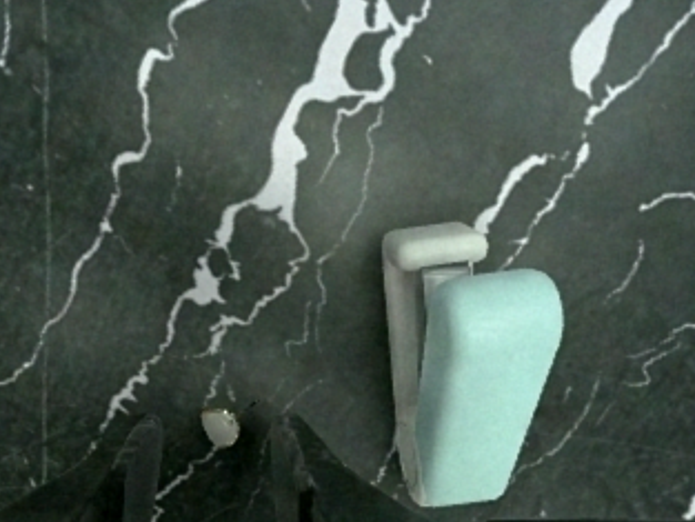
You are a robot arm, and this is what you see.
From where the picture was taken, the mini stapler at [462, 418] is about 13cm away.
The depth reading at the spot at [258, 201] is 16cm.
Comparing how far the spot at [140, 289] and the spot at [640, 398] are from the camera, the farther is the spot at [640, 398].
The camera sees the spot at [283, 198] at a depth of 16cm.
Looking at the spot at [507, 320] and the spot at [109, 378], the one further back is the spot at [109, 378].
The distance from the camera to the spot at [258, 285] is 16cm.
